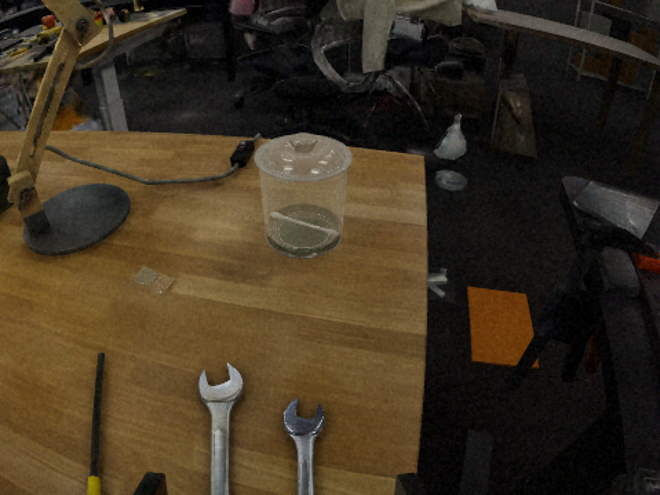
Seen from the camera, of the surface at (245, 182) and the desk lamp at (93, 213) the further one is the surface at (245, 182).
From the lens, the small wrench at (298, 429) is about 281 millimeters away.
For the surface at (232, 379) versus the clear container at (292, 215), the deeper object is the clear container at (292, 215).
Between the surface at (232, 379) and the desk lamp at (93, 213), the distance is 306 millimeters.
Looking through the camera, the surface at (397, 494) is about 138 millimeters away.
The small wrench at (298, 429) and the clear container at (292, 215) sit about 194 millimeters from each other.
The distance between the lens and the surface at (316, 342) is 352 millimeters.
